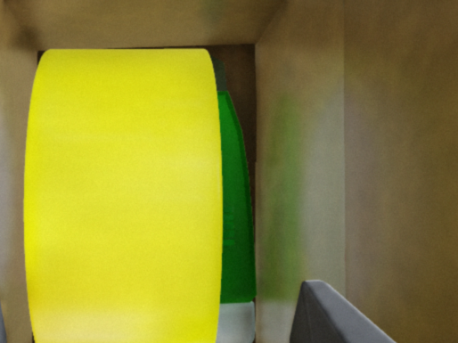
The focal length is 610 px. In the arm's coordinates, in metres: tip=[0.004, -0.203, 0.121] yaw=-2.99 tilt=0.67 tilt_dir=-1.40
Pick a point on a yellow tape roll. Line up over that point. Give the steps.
Yellow tape roll: pixel (156, 261)
Where the gripper would land: (146, 275)
Offset right in the image ≈ 0.002 m
Offset up in the image ≈ 0.003 m
Image right, in the arm's axes = (cos(yaw), sin(yaw)) = (cos(-2.99), sin(-2.99)) = (-0.989, -0.151)
Image up, in the arm's axes = (-sin(yaw), cos(yaw)) = (0.151, -0.989)
Move = offset right · image right + offset up · image up = 0.002 · (-0.989, -0.151) + 0.003 · (0.151, -0.989) = (-0.002, -0.003) m
Goal = tip + move = (0.004, -0.203) + (-0.002, -0.003) = (0.002, -0.206) m
Distance to move = √((-0.002)² + (-0.003)²) = 0.004 m
Lined up already (within 0.02 m)? 0.004 < 0.02, so yes
